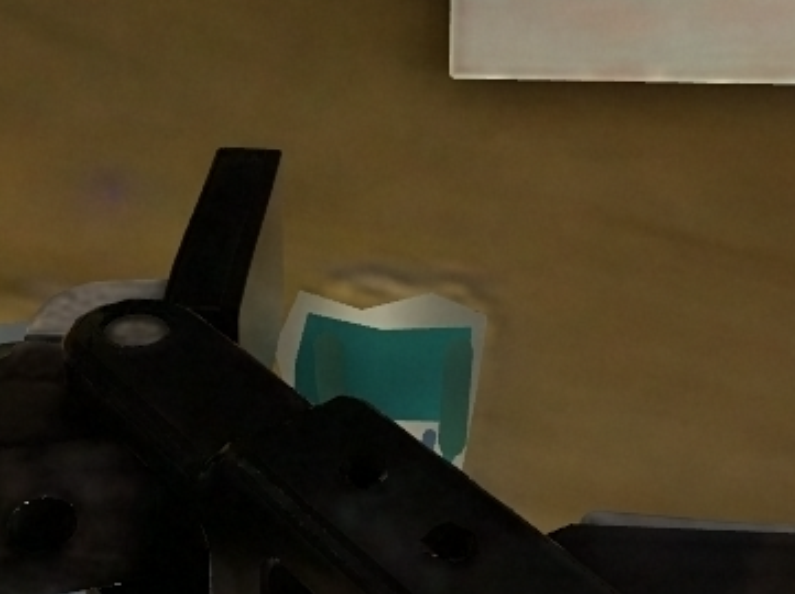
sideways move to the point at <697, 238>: 0.015 metres to the right
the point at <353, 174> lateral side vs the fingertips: Left
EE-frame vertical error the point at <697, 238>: 0.026 metres down
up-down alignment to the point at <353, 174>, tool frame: 0.018 metres down
